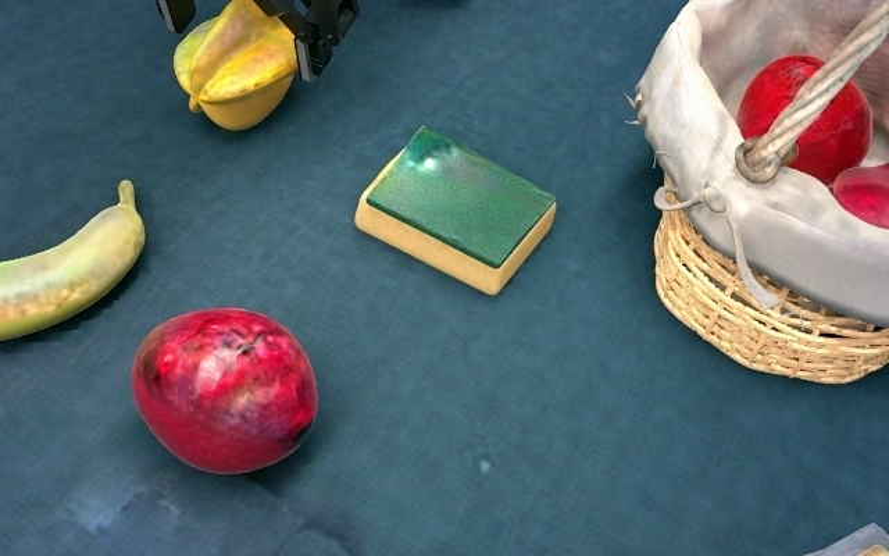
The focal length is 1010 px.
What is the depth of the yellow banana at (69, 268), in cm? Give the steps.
Physical span ≈ 3.4 cm
Endpoints: (55, 246), (93, 302)
Span in pixels = sqrt((93 - 55)^2 + (302 - 246)^2) = 68 px
Depth = focal length * physical span / span in pixels = 1010 * 3.4 / 68 = 50.5 cm
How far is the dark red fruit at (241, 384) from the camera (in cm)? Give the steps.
Physical span ≈ 7.8 cm
Endpoints: (141, 418), (309, 362)
Span in pixels = sqrt((309 - 141)^2 + (418 - 362)^2) = 177 px
Depth = focal length * physical span / span in pixels = 1010 * 7.8 / 177 = 44.5 cm
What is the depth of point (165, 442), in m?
0.450
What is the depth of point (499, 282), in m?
0.562
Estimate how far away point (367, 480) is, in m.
0.489
